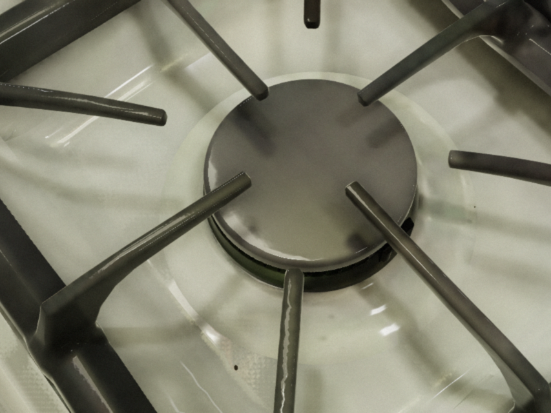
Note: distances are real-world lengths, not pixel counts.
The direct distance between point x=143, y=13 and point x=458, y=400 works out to 204 mm.
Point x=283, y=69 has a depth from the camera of 447 mm.
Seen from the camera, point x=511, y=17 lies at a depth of 401 mm.
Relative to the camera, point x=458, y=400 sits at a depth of 376 mm.
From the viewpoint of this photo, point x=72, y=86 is 441 mm away.
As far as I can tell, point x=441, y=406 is 377 mm from the camera.
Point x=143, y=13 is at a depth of 448 mm.
